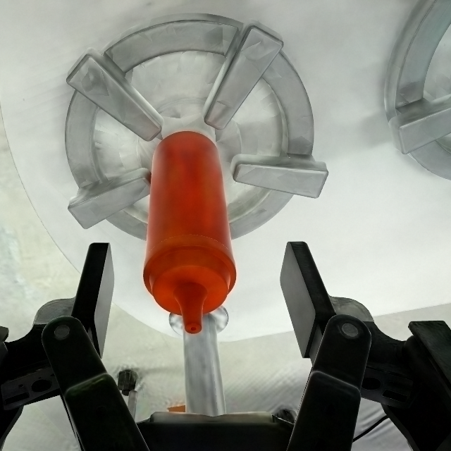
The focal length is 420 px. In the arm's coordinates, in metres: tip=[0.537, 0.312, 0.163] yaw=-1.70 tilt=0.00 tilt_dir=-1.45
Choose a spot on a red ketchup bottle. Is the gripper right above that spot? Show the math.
Red ketchup bottle: pixel (195, 183)
Spot straight below the gripper: (189, 163)
Offset right in the image ~ 0.001 m
Offset up in the image ~ 0.016 m, ignoring height (the point only appears below the landing spot because of the viewpoint)
Image right, in the arm's axes = (cos(yaw), sin(yaw)) = (cos(-1.70), sin(-1.70)) = (-0.129, -0.992)
Image up, in the arm's axes = (-sin(yaw), cos(yaw)) = (0.992, -0.129)
Move = offset right * image right + offset up * image up = 0.001 * (-0.129, -0.992) + 0.016 * (0.992, -0.129) = (0.016, -0.003) m
Goal = tip + move = (0.537, 0.312) + (0.016, -0.003) = (0.553, 0.309) m
Distance to move = sqrt(0.016**2 + (-0.003)**2) = 0.016 m
Lined up (within 0.02 m)? 0.016 < 0.02, so yes
